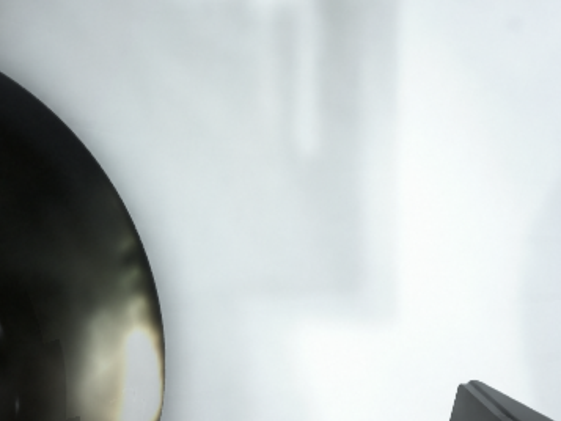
Work out how far the spot at [107, 291] is from the camera's viewpoint.
A. 24.8 cm
B. 53.0 cm
A
Work out how far the spot at [421, 217] is from the camera's viewpoint.
A. 39.8 cm
B. 26.4 cm
B
Work out how far the spot at [214, 200] is from the camera's viewpoint.
A. 37.9 cm
B. 77.9 cm
C. 54.3 cm
D. 26.4 cm
D
Work out how far the spot at [443, 357] is from the camera's viewpoint.
A. 8.3 cm
B. 48.3 cm
C. 14.9 cm
D. 26.8 cm
D
Work out how far the spot at [315, 244] is from the camera's viewpoint.
A. 26.5 cm
B. 13.4 cm
C. 52.4 cm
A
